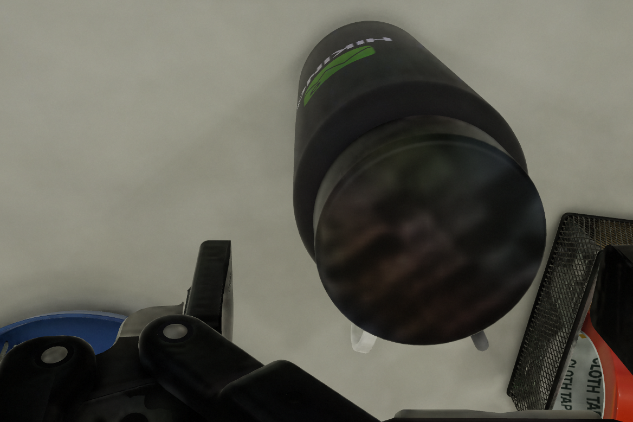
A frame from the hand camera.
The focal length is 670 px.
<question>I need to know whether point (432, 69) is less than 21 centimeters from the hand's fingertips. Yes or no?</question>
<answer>Yes</answer>
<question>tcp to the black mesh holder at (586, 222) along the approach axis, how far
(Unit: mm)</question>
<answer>245 millimeters</answer>
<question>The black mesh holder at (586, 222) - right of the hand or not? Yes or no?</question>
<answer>Yes</answer>
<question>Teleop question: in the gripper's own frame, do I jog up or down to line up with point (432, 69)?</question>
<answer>Up</answer>
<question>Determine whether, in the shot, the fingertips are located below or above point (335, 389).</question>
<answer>Above</answer>
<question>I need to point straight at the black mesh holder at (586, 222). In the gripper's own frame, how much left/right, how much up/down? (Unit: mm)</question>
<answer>Right: 166 millimeters, then down: 99 millimeters</answer>
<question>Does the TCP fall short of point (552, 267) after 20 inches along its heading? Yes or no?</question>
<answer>No</answer>
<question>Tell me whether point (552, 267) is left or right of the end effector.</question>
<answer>Right</answer>
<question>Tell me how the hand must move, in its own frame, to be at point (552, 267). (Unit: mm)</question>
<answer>Right: 148 millimeters, then down: 131 millimeters, then forward: 242 millimeters</answer>
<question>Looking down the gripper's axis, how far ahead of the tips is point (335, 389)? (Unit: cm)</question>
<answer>24.8 centimeters</answer>
